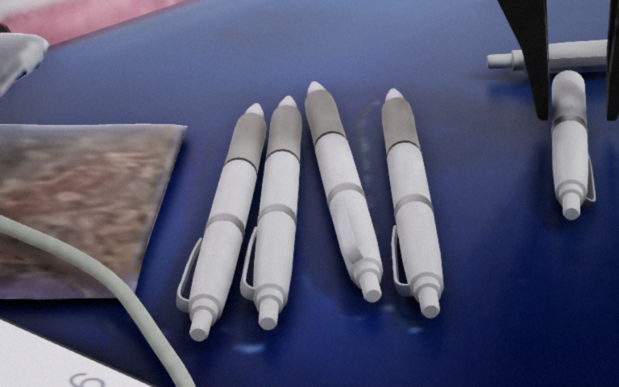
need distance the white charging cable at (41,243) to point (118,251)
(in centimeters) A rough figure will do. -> about 2 cm
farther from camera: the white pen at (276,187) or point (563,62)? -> point (563,62)
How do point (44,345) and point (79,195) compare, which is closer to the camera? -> point (44,345)
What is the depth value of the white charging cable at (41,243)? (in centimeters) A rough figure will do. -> about 49 cm
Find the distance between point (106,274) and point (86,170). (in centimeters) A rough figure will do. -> about 8 cm
